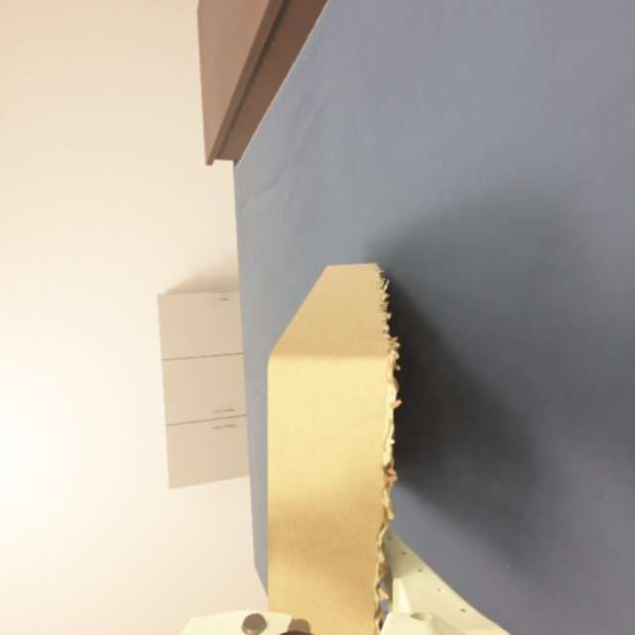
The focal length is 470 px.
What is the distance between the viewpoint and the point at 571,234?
189 millimetres

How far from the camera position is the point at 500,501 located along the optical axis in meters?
0.237

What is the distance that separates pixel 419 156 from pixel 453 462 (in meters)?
0.187

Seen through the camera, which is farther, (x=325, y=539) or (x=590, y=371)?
(x=590, y=371)

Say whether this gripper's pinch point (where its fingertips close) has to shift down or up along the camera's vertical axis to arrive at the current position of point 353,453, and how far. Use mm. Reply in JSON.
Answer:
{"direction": "up", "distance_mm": 43}

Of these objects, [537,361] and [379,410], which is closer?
[379,410]

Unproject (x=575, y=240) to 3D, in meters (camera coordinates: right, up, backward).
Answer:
(0.104, 0.031, -0.187)

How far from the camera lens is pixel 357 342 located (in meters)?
0.136

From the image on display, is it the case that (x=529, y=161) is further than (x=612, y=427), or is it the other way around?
(x=529, y=161)

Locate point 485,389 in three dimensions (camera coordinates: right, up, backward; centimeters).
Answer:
(8.8, -3.8, -24.3)

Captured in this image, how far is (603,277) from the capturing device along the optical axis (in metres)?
0.177

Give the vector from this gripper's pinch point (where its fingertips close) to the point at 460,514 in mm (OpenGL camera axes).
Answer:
(80, -33, -92)

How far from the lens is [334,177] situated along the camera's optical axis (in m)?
0.417

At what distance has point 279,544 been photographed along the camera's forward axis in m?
0.139

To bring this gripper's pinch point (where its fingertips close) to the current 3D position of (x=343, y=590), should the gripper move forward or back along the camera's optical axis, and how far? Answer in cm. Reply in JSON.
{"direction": "back", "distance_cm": 4.0}

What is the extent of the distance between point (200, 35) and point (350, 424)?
1.766 m

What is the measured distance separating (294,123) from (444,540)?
0.434 meters

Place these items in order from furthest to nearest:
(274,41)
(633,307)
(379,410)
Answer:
(274,41) → (633,307) → (379,410)

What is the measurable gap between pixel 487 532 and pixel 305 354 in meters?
0.185

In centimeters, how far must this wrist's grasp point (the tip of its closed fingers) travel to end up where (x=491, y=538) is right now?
11.7

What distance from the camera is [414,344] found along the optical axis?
30.7 centimetres

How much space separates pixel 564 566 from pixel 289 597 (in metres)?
0.132

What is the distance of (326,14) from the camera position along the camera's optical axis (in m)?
0.413

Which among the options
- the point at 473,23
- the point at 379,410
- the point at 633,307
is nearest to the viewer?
the point at 379,410

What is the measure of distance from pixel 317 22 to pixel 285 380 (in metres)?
0.425

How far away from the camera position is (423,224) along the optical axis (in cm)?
28.9

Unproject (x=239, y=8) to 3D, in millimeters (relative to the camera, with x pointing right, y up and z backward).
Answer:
(-163, 646, -973)
